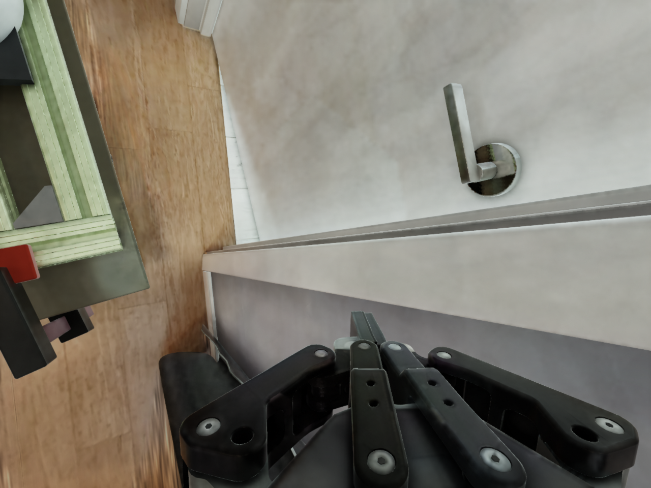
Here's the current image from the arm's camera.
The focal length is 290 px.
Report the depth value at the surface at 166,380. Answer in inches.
Looking through the camera, the surface at 166,380 is about 32.0 in away.

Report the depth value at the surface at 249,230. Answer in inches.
Looking through the camera, the surface at 249,230 is about 46.1 in away.

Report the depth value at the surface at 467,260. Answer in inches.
Looking through the camera, the surface at 467,260 is about 7.8 in away.

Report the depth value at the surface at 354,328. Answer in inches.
Looking through the camera, the surface at 354,328 is about 6.0 in away.

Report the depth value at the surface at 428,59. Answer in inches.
Looking through the camera, the surface at 428,59 is about 16.8 in away.

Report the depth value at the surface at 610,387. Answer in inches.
Looking through the camera, the surface at 610,387 is about 6.3 in away.

